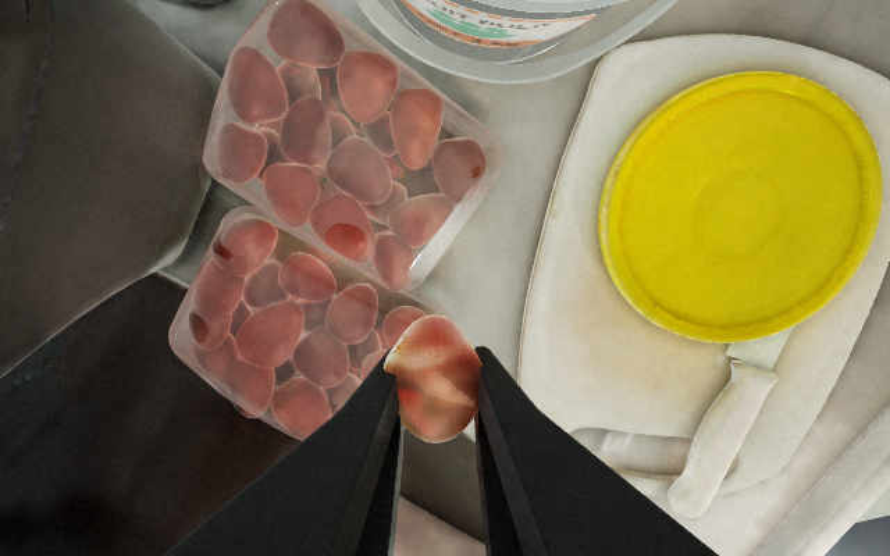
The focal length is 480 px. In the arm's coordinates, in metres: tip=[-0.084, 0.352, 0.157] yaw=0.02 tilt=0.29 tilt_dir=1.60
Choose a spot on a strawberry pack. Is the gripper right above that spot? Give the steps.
Strawberry pack: at (380, 141)
Where the gripper would land: (439, 239)
Gap right in the picture ≈ -0.030 m
Gap up in the picture ≈ 0.055 m
Picture right, in the arm's axes = (cos(yaw), sin(yaw)) = (cos(0.02), sin(0.02)) = (1.000, 0.020)
Picture up, in the arm's axes = (-sin(yaw), cos(yaw)) = (-0.020, 1.000)
Move = gap right * picture right + gap up * picture up = -0.030 * (1.000, 0.020) + 0.055 * (-0.020, 1.000) = (-0.031, 0.054) m
New position = tip + move = (-0.084, 0.352) + (-0.031, 0.054) = (-0.115, 0.406) m
Length of the move = sqrt((-0.031)^2 + 0.054^2) = 0.062 m
Lined up (within 0.02 m)? 0.062 >= 0.02, so no
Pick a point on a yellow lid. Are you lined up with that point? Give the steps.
Yellow lid: at (754, 235)
Where the gripper would land: (439, 239)
Gap right in the picture ≈ 0.196 m
Gap up in the picture ≈ -0.002 m
Picture right, in the arm's axes = (cos(yaw), sin(yaw)) = (cos(0.02), sin(0.02)) = (1.000, 0.020)
Picture up, in the arm's axes = (-sin(yaw), cos(yaw)) = (-0.020, 1.000)
Move = gap right * picture right + gap up * picture up = 0.196 * (1.000, 0.020) + (-0.002) * (-0.020, 1.000) = (0.196, 0.002) m
New position = tip + move = (-0.084, 0.352) + (0.196, 0.002) = (0.112, 0.354) m
Length of the move = sqrt(0.196^2 + 0.002^2) = 0.196 m
Lined up (within 0.02 m)? 0.196 >= 0.02, so no
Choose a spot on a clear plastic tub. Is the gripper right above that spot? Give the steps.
Clear plastic tub: at (480, 56)
Where the gripper would land: (439, 239)
Gap right in the picture ≈ 0.023 m
Gap up in the picture ≈ 0.100 m
Picture right, in the arm's axes = (cos(yaw), sin(yaw)) = (cos(0.02), sin(0.02)) = (1.000, 0.020)
Picture up, in the arm's axes = (-sin(yaw), cos(yaw)) = (-0.020, 1.000)
Move = gap right * picture right + gap up * picture up = 0.023 * (1.000, 0.020) + 0.100 * (-0.020, 1.000) = (0.021, 0.100) m
New position = tip + move = (-0.084, 0.352) + (0.021, 0.100) = (-0.063, 0.452) m
Length of the move = sqrt(0.021^2 + 0.100^2) = 0.102 m
Lined up (within 0.02 m)? 0.102 >= 0.02, so no
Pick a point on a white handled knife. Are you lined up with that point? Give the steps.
White handled knife: at (734, 398)
Where the gripper would land: (439, 239)
Gap right in the picture ≈ 0.198 m
Gap up in the picture ≈ -0.111 m
Picture right, in the arm's axes = (cos(yaw), sin(yaw)) = (cos(0.02), sin(0.02)) = (1.000, 0.020)
Picture up, in the arm's axes = (-sin(yaw), cos(yaw)) = (-0.020, 1.000)
Move = gap right * picture right + gap up * picture up = 0.198 * (1.000, 0.020) + (-0.111) * (-0.020, 1.000) = (0.200, -0.107) m
New position = tip + move = (-0.084, 0.352) + (0.200, -0.107) = (0.116, 0.245) m
Length of the move = sqrt(0.200^2 + (-0.107)^2) = 0.227 m
Lined up (within 0.02 m)? 0.227 >= 0.02, so no
